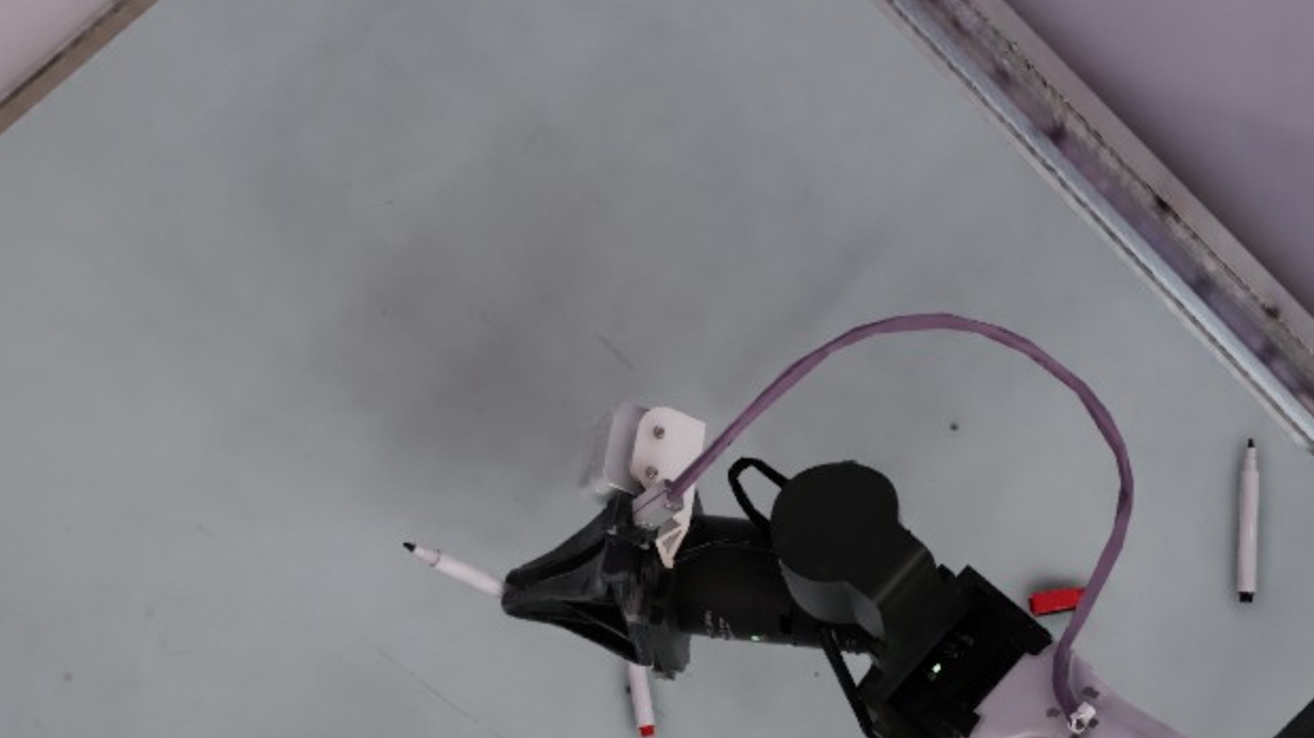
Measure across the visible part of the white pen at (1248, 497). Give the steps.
Actual size ≈ 8.8 cm
Opposite edges: (1246, 601), (1250, 439)
Size in the image = √((1250 - 1246)² + (601 - 439)²) = 162 px
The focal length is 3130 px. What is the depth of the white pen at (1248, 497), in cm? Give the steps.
Depth = focal length × actual size / size in the image = 3130 × 8.8 / 162 = 170.0 cm
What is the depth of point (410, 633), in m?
1.651
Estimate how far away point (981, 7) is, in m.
1.757
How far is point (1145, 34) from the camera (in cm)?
164.6
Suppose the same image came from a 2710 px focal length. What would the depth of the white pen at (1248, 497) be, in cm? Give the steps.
Depth = focal length × actual size / size in the image = 2710 × 8.8 / 162 = 147.2 cm
